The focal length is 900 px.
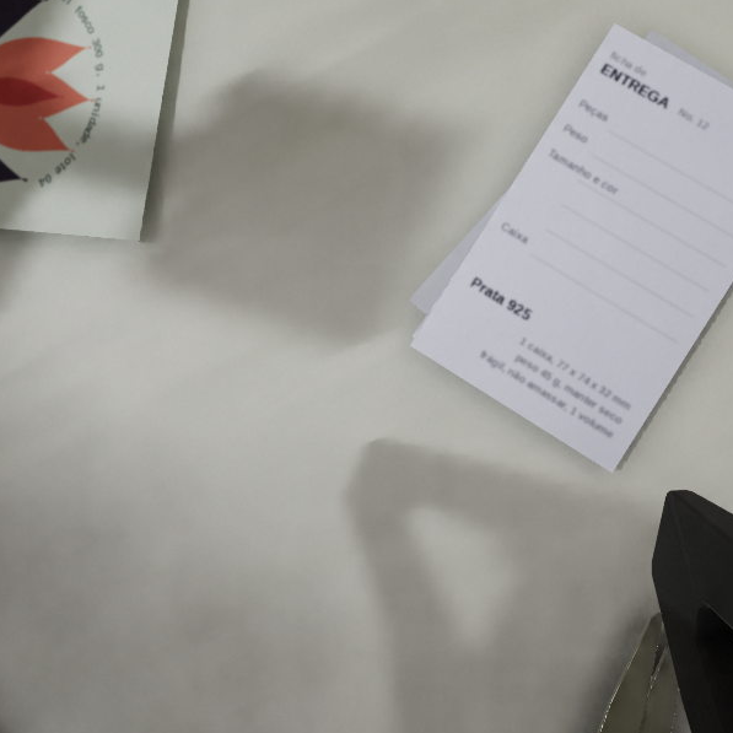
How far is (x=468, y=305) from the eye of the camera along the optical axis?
185 mm

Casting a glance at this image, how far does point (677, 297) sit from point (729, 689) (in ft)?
0.309

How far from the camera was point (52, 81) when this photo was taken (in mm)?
194

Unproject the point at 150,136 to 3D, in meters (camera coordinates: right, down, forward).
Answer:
(-0.047, -0.050, 0.191)

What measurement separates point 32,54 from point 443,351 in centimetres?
11.2

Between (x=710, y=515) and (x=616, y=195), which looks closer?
(x=710, y=515)

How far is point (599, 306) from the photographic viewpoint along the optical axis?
0.599 feet

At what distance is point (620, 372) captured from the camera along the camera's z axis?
18.2 centimetres

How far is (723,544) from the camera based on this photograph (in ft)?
0.328

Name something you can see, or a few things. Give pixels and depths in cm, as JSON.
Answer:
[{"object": "white paper slips", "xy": [613, 324], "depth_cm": 18.2}]

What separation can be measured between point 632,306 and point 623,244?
13 millimetres

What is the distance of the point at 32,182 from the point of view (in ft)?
0.633

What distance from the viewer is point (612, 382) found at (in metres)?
0.182

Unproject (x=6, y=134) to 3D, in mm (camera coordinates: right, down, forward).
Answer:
(-79, -51, 194)

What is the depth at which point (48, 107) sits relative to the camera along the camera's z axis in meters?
0.194

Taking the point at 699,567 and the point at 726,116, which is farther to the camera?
the point at 726,116

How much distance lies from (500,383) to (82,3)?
12.3 centimetres

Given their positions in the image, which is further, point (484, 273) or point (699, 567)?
point (484, 273)
